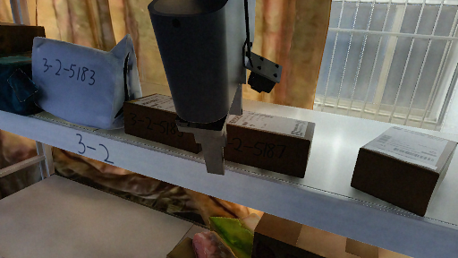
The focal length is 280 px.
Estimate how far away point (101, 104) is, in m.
0.47
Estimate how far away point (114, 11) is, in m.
0.90
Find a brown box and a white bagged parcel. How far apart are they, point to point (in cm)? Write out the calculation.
Brown box: at (420, 163), depth: about 31.1 cm
White bagged parcel: at (90, 101), depth: about 47.6 cm
Difference across the image: about 46.0 cm
Depth difference = 47.6 - 31.1 = 16.5 cm
Distance = sqrt(difference across the image^2 + depth difference^2) = sqrt(46.0^2 + 16.5^2) = 48.9 cm
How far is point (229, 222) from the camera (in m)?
0.80
